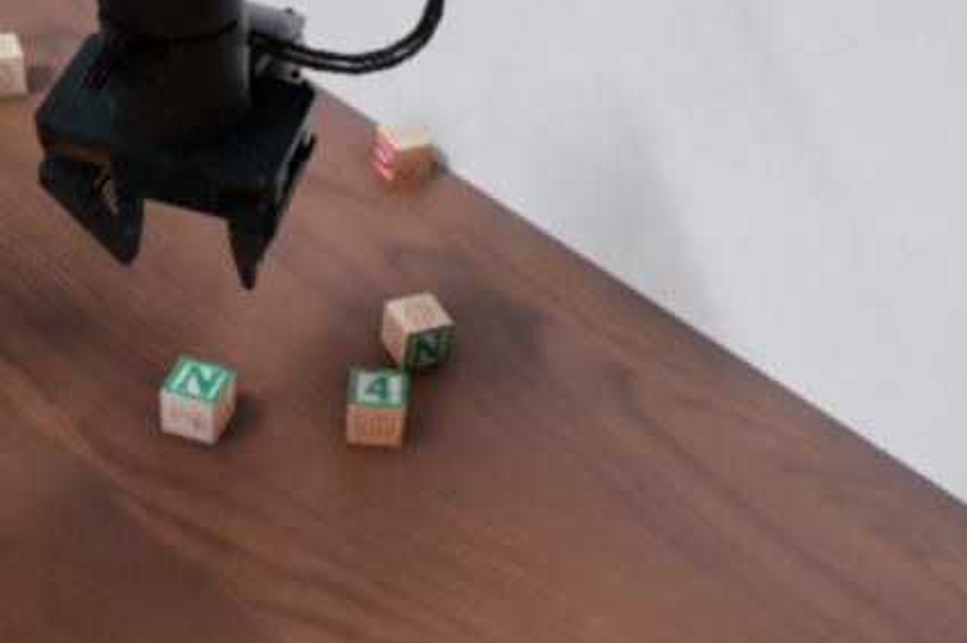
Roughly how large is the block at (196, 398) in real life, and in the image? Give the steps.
Actual span: about 4.1 cm
Edges: (186, 437), (207, 362)
Span in pixels = sqrt((207 - 186)^2 + (437 - 362)^2) = 78 px
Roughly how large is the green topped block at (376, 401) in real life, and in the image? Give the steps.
Actual span: about 4.1 cm
Edges: (373, 444), (380, 369)
Span in pixels = sqrt((380 - 373)^2 + (444 - 369)^2) = 75 px
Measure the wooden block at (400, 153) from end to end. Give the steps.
Actual span: about 4.4 cm
Edges: (372, 159), (433, 147)
Span in pixels = sqrt((433 - 372)^2 + (159 - 147)^2) = 62 px
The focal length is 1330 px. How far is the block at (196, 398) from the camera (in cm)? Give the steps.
Distance = focal length * actual span / span in pixels = 1330 * 4.1 / 78 = 69.9 cm
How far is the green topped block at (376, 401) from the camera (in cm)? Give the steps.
Distance = focal length * actual span / span in pixels = 1330 * 4.1 / 75 = 72.7 cm
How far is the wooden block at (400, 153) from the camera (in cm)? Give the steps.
Distance = focal length * actual span / span in pixels = 1330 * 4.4 / 62 = 94.4 cm
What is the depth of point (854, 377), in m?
0.795
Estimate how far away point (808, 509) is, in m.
0.757
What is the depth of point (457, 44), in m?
0.872
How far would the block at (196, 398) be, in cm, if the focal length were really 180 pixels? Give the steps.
Distance = focal length * actual span / span in pixels = 180 * 4.1 / 78 = 9.5 cm
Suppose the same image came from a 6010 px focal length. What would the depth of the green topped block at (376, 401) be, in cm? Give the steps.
Distance = focal length * actual span / span in pixels = 6010 * 4.1 / 75 = 328.5 cm
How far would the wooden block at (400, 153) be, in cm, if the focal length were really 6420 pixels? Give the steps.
Distance = focal length * actual span / span in pixels = 6420 * 4.4 / 62 = 455.6 cm
